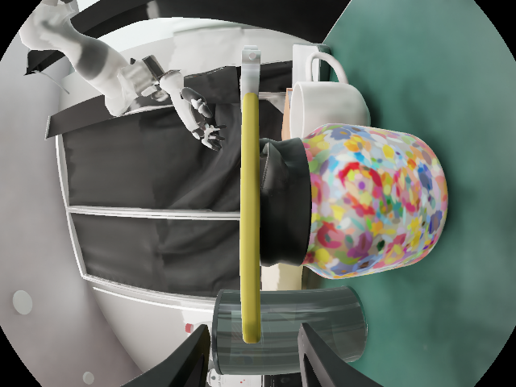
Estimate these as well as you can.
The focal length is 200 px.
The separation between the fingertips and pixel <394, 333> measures 158 mm.
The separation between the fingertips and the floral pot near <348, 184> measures 87 mm.
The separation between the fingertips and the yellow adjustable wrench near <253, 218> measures 58 mm.
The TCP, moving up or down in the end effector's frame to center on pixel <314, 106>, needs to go 125 mm up.
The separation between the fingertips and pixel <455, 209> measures 145 mm.
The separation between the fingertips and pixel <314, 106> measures 188 mm.
